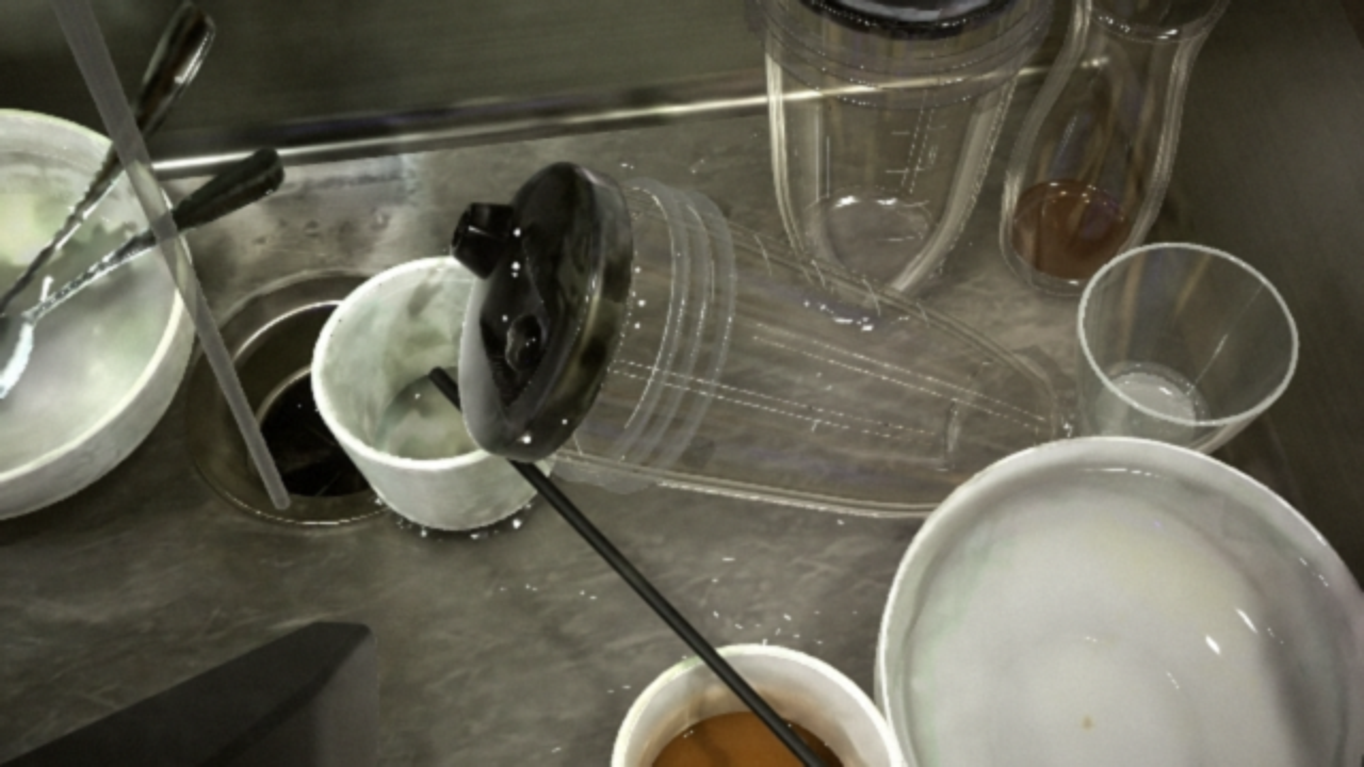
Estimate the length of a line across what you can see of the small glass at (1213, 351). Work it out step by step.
Real size ≈ 7.6 cm
Edges: (1076, 330), (1295, 364)
Apparent size = √((1295 - 1076)² + (364 - 330)²) = 222 px
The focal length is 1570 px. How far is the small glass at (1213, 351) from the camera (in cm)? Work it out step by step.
Depth = focal length × real size / apparent size = 1570 × 7.6 / 222 = 53.7 cm
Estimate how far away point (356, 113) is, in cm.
66.9
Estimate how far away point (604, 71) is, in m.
0.671
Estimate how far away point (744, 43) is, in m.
0.671
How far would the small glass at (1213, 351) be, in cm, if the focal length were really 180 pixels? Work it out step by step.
Depth = focal length × real size / apparent size = 180 × 7.6 / 222 = 6.2 cm
